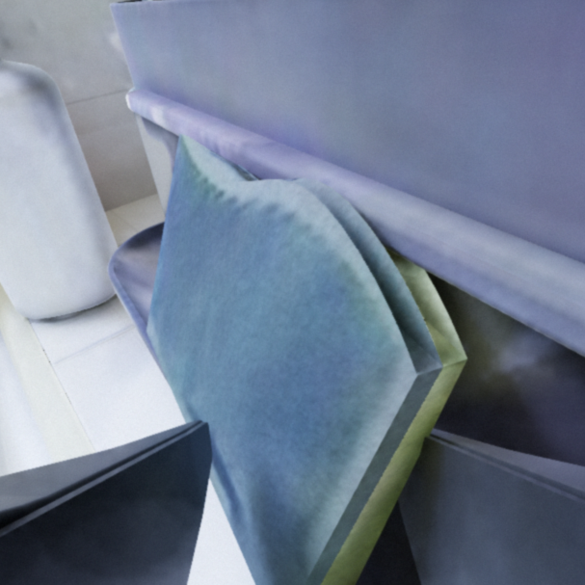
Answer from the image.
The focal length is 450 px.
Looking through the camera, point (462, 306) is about 7.4 centimeters away.
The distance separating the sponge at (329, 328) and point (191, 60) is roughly 10.3 centimeters.
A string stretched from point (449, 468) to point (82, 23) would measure 40.4 centimeters.
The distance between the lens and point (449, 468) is 6.6 centimeters.
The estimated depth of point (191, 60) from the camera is 13.7 centimeters.
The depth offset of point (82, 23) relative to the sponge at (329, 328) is 26.5 centimeters.
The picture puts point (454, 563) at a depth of 6.5 centimeters.
